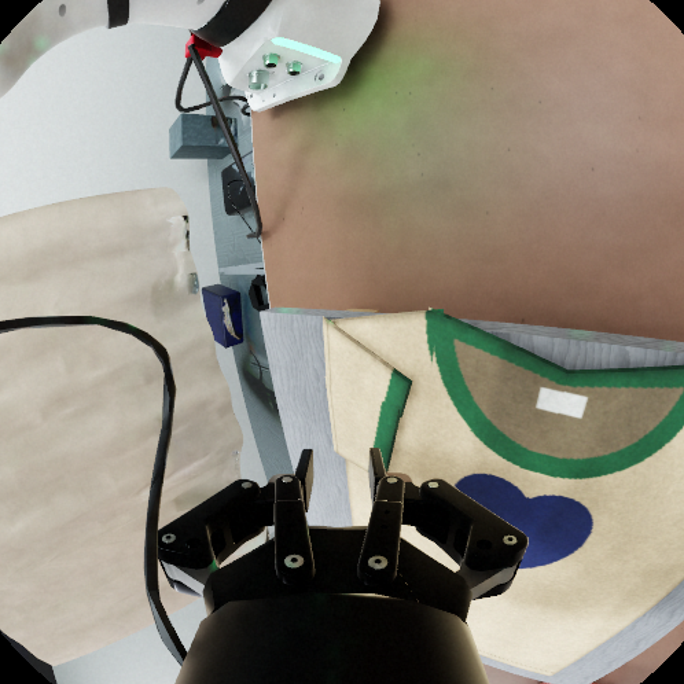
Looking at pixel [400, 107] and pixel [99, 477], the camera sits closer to pixel [400, 107].
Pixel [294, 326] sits 25.6 cm from the camera.
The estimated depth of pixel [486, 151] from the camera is 20.3 cm.
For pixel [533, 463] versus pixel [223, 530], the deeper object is pixel [533, 463].
